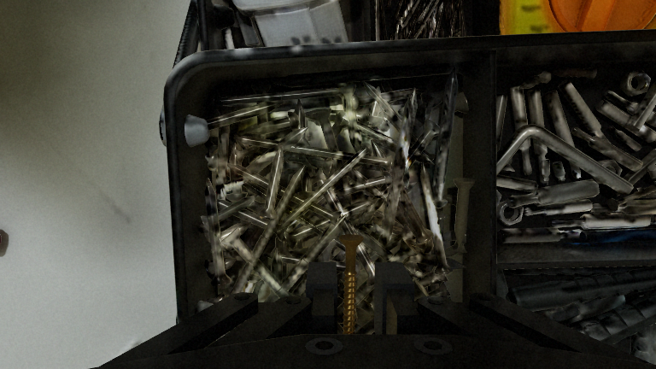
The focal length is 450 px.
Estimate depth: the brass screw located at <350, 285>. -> 12.1 centimeters
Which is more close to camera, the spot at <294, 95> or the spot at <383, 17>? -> The spot at <294, 95>
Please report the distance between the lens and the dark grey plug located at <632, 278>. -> 12.6 centimeters
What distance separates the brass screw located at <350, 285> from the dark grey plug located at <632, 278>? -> 7.9 centimeters
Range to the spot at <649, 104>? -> 12.5 centimeters
